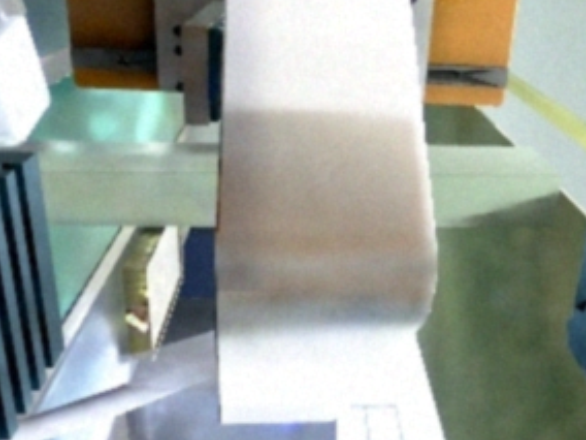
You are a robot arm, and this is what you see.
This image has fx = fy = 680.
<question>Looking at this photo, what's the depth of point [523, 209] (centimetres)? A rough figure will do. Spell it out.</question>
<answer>Fifty-five centimetres.</answer>
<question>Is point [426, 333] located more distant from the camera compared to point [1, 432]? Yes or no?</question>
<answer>Yes.</answer>
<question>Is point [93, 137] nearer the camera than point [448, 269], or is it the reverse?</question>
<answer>Point [448, 269].</answer>
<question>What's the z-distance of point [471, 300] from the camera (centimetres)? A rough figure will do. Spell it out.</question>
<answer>Eighty-two centimetres.</answer>
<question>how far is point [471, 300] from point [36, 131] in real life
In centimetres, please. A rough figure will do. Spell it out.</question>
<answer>Sixty-eight centimetres.</answer>
